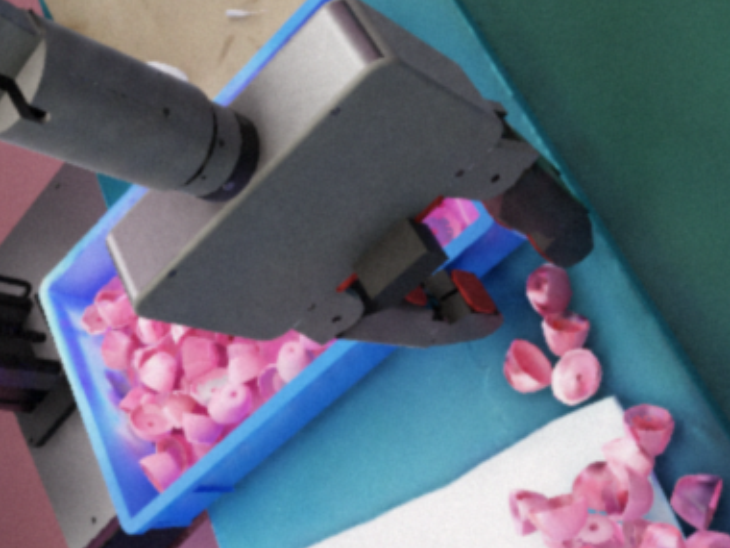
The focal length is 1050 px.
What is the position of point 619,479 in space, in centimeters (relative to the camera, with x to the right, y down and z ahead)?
(15.4, 12.5, 65.3)

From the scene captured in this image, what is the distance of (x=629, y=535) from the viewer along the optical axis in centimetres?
67.6

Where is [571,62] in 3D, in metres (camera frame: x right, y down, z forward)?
(0.155, -0.160, 0.800)

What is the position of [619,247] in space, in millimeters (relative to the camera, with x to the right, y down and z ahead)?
(179, -19, 752)

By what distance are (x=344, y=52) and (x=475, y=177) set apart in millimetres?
128

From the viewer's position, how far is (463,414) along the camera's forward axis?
77.0cm

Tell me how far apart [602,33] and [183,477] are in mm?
461

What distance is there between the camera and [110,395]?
0.914 meters

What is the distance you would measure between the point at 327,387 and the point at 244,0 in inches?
15.48

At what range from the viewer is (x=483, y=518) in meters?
0.741

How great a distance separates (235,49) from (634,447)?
0.528 m

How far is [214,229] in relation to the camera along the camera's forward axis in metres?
0.469

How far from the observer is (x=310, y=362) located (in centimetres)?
78.3

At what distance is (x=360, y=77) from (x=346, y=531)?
461mm

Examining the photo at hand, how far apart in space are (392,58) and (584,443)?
1.198 feet

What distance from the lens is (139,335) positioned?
2.918 feet

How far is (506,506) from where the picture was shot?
2.404 ft

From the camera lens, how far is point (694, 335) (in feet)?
2.335
